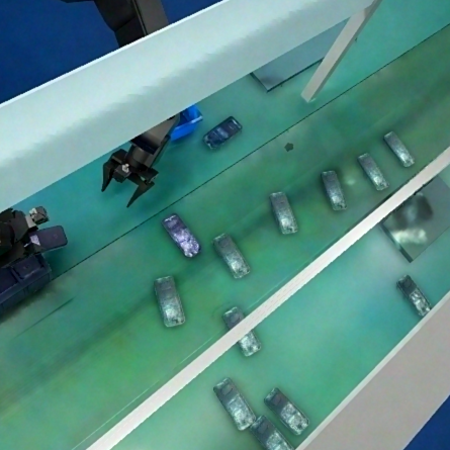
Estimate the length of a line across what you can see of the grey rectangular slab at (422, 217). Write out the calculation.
Actual span ≈ 13.2 cm
Edges: (408, 201), (439, 236)
Span in pixels = √((439 - 408)² + (236 - 201)²) = 47 px
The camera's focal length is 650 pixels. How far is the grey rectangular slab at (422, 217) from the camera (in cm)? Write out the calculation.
Distance = focal length × actual span / span in pixels = 650 × 13.2 / 47 = 182.6 cm
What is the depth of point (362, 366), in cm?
161.5
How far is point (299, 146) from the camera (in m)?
1.80
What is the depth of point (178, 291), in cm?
151.1
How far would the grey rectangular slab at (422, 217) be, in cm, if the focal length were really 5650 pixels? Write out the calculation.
Distance = focal length × actual span / span in pixels = 5650 × 13.2 / 47 = 1586.8 cm
